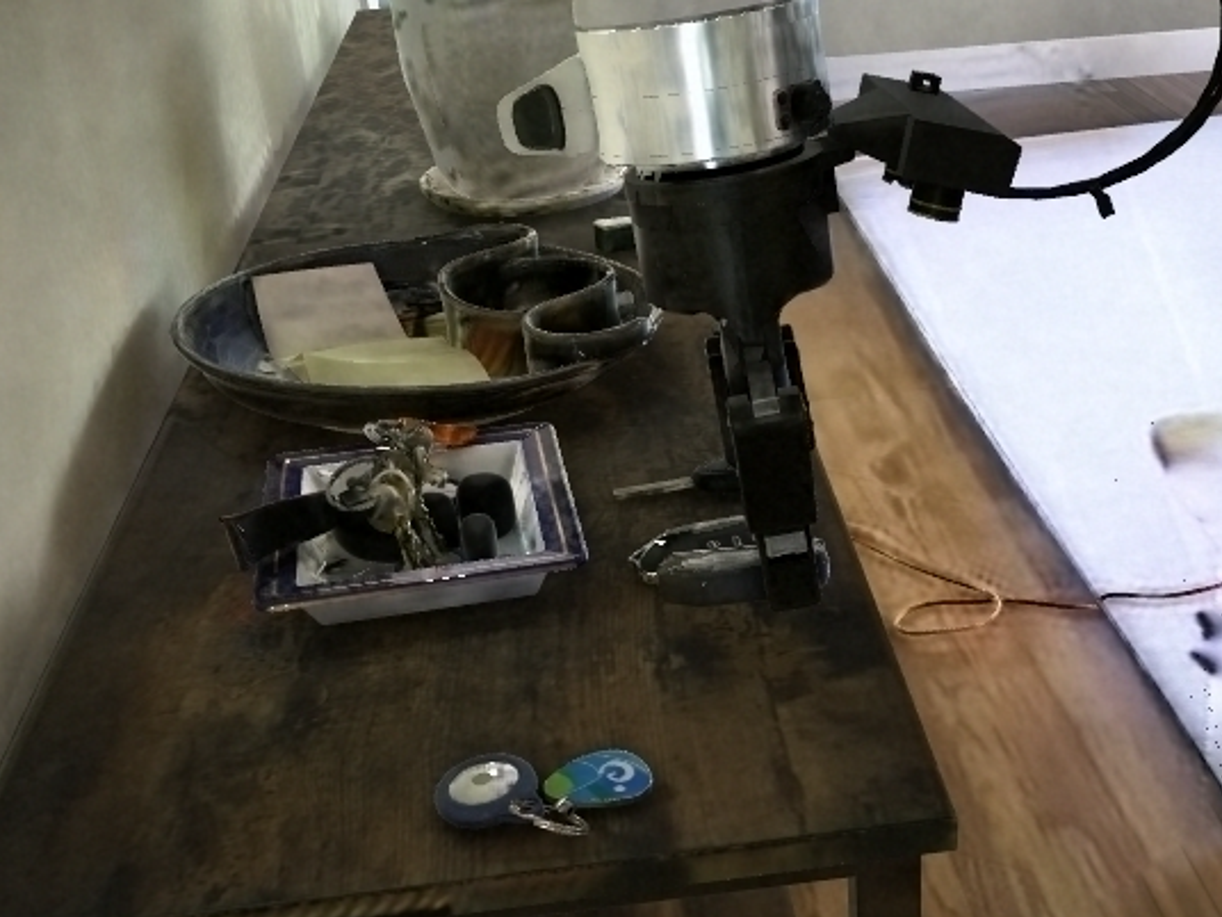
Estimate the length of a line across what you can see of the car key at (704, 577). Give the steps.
True span ≈ 4.4 cm
Opposite edges: (656, 582), (763, 573)
Span in pixels = √((763 − 656)² + (582 − 573)²) = 107 px
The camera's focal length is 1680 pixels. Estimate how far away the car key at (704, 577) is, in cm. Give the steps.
Distance from the camera = focal length × true span ÷ span in pixels = 1680 × 4.4 ÷ 107 = 69.1 cm
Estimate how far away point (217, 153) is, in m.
1.255
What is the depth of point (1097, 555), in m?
2.359
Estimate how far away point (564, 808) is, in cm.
60.3
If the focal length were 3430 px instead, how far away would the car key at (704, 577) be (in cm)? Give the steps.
Distance from the camera = focal length × true span ÷ span in pixels = 3430 × 4.4 ÷ 107 = 141.0 cm
